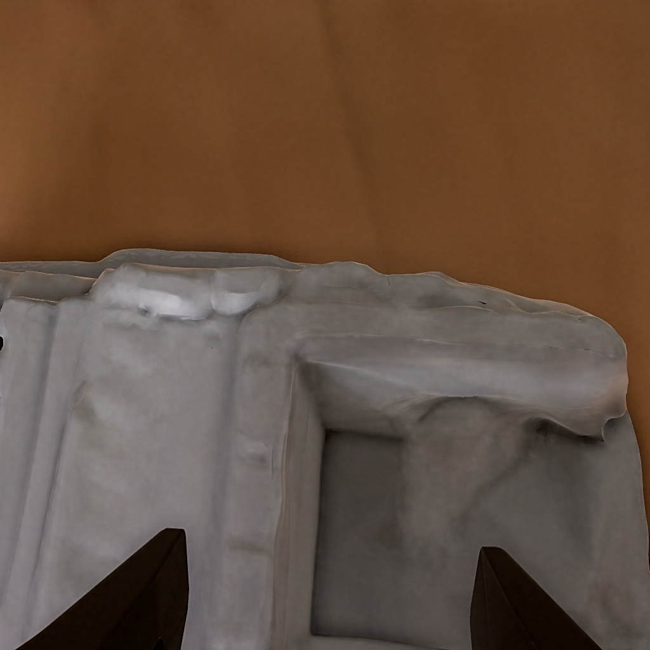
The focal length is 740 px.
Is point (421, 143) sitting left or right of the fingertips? right
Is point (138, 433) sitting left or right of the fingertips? left
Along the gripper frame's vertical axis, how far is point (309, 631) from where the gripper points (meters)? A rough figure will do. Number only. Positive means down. 0.07
